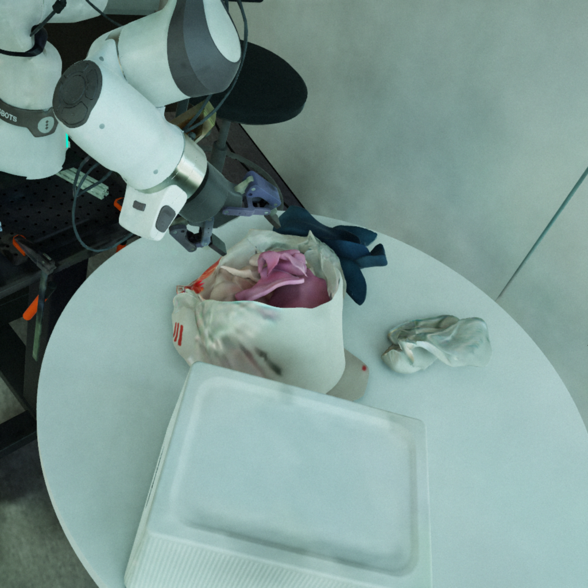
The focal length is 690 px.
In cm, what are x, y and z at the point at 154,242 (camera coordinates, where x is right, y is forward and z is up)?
(-27.8, 138.4, 10.2)

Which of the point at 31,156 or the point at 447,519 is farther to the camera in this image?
the point at 31,156

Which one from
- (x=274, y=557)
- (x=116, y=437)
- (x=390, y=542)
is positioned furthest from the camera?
(x=116, y=437)

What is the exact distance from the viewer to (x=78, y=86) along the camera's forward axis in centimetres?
70.6

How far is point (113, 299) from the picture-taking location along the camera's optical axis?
4.106 feet

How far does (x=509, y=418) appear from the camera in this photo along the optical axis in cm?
131.9

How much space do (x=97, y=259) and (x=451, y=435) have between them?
4.857 feet

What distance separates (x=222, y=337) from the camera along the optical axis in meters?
1.133

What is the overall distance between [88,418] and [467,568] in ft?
2.069

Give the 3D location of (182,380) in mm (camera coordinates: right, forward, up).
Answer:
(-187, 1170, -146)

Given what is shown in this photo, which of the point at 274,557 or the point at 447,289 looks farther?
the point at 447,289

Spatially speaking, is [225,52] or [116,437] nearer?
[225,52]

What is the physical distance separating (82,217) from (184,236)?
519 mm

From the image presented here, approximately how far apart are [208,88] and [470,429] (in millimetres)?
818

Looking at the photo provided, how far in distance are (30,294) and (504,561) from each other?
3.583ft

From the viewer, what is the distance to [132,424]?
108.5 centimetres

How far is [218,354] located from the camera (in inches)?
45.41

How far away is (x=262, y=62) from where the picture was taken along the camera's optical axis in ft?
6.851

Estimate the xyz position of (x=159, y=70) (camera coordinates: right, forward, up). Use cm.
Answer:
(-14.4, 74.2, 23.8)

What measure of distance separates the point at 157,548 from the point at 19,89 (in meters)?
0.801

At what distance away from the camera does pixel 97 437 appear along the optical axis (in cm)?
105.3

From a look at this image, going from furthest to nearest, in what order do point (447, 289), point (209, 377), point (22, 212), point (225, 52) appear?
point (447, 289) → point (22, 212) → point (209, 377) → point (225, 52)

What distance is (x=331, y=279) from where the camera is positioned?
1299 millimetres
